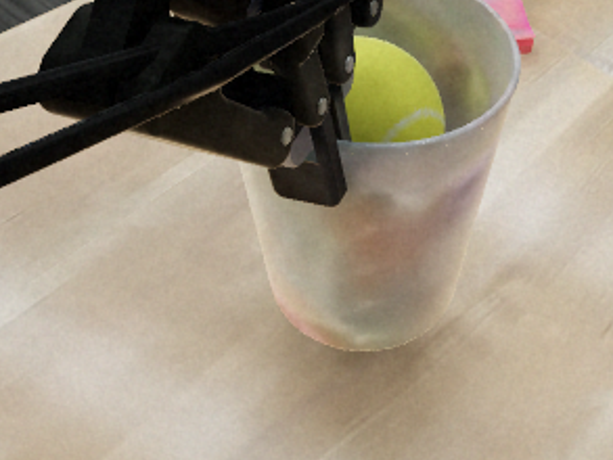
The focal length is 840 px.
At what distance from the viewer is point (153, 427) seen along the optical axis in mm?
358

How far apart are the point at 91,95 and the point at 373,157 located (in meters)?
0.100

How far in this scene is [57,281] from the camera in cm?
40.4

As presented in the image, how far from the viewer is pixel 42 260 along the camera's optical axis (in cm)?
41.2

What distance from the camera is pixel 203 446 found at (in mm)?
353

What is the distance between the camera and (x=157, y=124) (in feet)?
0.523

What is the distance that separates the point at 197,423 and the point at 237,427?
1.6 cm

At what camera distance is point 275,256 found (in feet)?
1.022

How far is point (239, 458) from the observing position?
0.349 m

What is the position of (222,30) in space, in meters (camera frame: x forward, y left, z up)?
(0.168, 0.016, 0.039)

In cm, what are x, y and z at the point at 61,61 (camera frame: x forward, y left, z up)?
(16.5, 4.5, 3.2)

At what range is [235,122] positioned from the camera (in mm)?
183

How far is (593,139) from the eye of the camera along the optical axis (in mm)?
470

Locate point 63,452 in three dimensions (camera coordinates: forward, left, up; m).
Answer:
(0.352, 0.091, -0.085)
